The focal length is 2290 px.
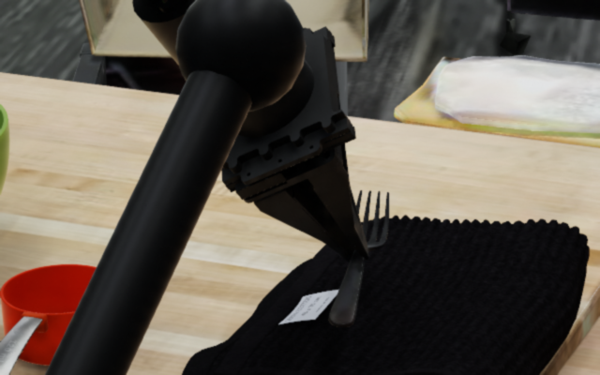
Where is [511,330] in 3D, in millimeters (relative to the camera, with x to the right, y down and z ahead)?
(121, 82, 1305)

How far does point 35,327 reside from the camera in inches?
52.88

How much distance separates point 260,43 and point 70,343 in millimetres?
113

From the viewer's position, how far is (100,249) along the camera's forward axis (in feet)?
5.030

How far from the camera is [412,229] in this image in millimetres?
1454

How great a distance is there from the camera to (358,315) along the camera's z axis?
135.2 cm

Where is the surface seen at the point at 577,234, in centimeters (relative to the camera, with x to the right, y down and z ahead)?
(17.1, 2.9, 140.8)

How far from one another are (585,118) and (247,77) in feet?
7.107

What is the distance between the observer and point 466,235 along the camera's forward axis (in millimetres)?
1423

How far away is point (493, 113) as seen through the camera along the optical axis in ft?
9.436

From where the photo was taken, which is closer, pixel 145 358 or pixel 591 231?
pixel 145 358

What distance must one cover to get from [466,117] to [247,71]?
217.1cm

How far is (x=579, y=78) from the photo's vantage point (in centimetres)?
298.9

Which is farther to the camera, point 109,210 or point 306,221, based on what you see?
point 109,210

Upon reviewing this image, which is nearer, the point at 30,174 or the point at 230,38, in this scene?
the point at 230,38

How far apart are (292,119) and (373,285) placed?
157 millimetres

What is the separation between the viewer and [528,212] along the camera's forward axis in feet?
5.181

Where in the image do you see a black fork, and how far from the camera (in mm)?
[348, 307], 1275 mm
